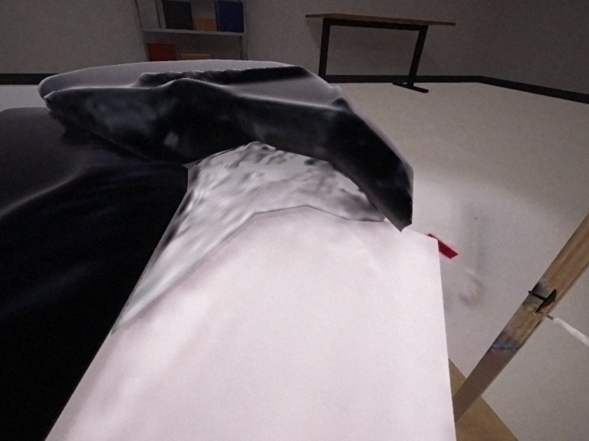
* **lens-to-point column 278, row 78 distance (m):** 0.133
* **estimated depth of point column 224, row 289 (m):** 0.067
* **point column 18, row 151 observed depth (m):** 0.075
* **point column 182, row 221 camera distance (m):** 0.080
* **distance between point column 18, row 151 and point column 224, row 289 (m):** 0.066
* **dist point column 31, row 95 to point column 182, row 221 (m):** 0.242
